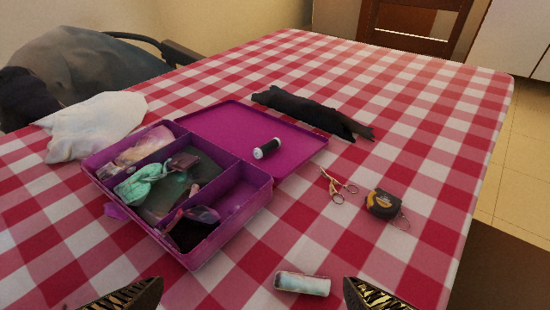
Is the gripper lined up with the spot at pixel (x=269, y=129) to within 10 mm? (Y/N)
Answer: N
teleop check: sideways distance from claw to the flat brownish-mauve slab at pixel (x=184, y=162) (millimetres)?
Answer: left by 140 mm
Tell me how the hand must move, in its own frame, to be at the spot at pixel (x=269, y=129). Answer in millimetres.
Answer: left by 1 mm / up by 24 mm / forward by 432 mm
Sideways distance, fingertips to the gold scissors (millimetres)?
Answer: right by 97 mm
